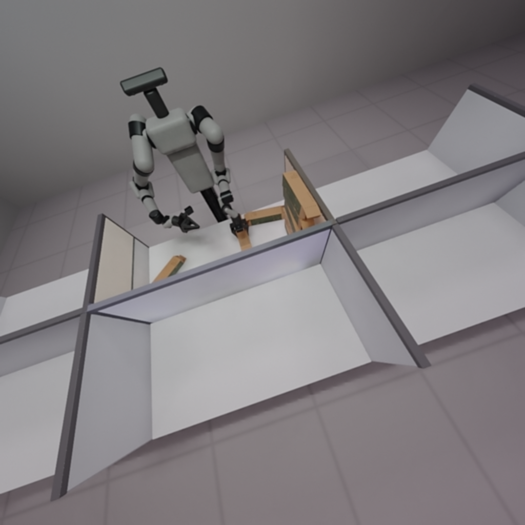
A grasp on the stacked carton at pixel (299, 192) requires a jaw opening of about nine centimetres.
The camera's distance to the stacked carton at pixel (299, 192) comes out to seventy-three centimetres.
